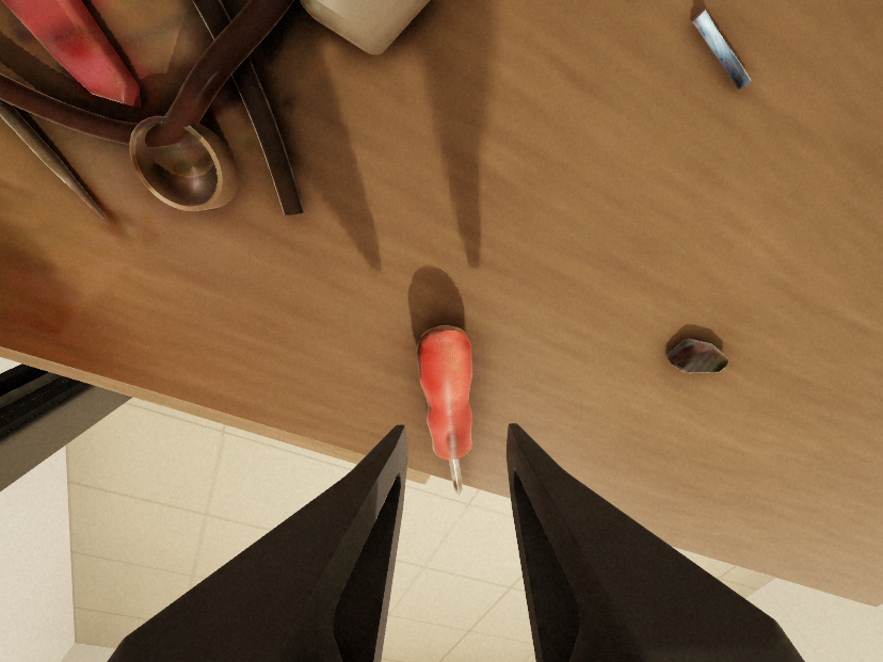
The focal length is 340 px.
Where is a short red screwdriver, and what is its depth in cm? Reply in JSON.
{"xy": [448, 415], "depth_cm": 13.8}
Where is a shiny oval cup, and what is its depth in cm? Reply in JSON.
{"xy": [209, 163], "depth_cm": 10.9}
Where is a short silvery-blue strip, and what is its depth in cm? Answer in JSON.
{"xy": [729, 61], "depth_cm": 10.1}
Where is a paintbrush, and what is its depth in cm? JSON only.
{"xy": [82, 43], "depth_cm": 9.1}
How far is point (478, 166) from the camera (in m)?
0.115
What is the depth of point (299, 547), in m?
0.053
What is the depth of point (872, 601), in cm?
26.3
